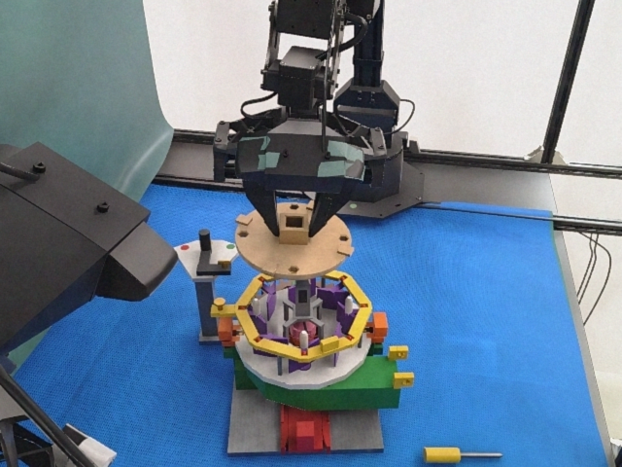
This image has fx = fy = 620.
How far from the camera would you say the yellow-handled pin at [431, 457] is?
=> 63.0 centimetres
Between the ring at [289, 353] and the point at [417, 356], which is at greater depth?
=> The point at [417, 356]
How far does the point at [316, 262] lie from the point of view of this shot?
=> 58.4 centimetres
